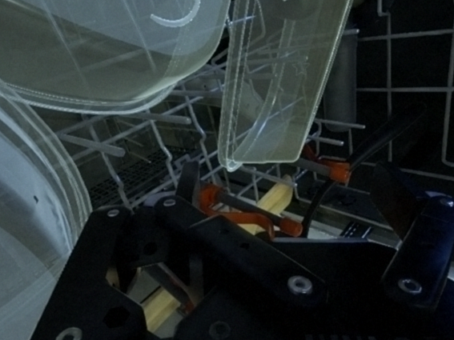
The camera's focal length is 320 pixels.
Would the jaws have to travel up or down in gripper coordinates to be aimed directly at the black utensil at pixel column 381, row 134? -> In the end effector's frame, the vertical direction toward the black utensil at pixel column 381, row 134 is down.
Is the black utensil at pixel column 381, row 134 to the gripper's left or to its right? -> Confirmed: right.
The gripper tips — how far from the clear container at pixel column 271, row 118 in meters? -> 0.052 m in a straight line.
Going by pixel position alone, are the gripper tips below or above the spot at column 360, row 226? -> In the photo, the gripper tips are above the spot at column 360, row 226.
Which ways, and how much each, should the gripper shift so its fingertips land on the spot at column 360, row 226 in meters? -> The move is 0.135 m to the right, 0.160 m down and 0.168 m forward.
